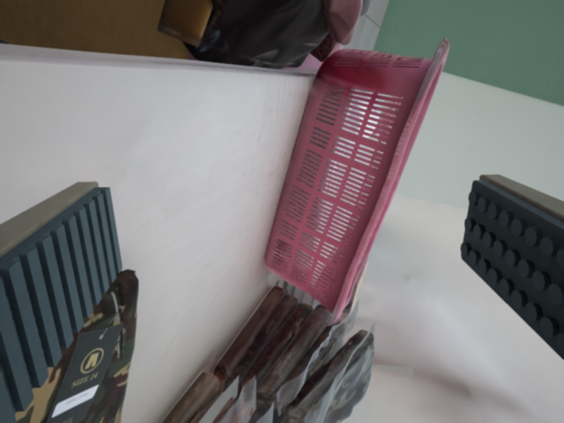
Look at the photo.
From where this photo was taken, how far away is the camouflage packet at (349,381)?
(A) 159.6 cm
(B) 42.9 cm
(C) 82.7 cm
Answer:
(C)
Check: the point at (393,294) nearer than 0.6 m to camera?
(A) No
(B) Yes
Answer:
(A)
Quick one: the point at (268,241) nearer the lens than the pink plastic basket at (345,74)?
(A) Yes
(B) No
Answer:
(B)
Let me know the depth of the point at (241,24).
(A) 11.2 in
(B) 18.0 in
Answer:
(B)
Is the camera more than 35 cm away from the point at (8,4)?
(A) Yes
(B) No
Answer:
(A)
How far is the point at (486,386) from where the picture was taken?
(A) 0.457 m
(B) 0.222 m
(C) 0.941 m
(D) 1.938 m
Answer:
(C)
